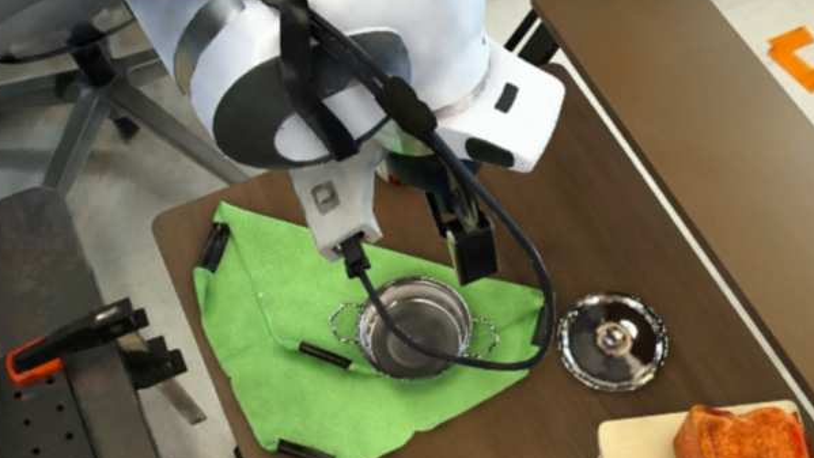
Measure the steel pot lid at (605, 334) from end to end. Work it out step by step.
True span ≈ 9.8 cm
Edges: (574, 303), (650, 379)
Span in the image = √((650 − 574)² + (379 − 303)²) = 107 px
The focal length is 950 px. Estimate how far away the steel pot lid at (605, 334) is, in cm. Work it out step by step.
Depth = focal length × true span ÷ span in the image = 950 × 9.8 ÷ 107 = 87.0 cm
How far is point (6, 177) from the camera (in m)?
1.75
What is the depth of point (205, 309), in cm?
85.0
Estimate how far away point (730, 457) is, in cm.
62.4
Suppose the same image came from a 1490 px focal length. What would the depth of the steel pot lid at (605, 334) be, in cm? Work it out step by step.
Depth = focal length × true span ÷ span in the image = 1490 × 9.8 ÷ 107 = 136.5 cm
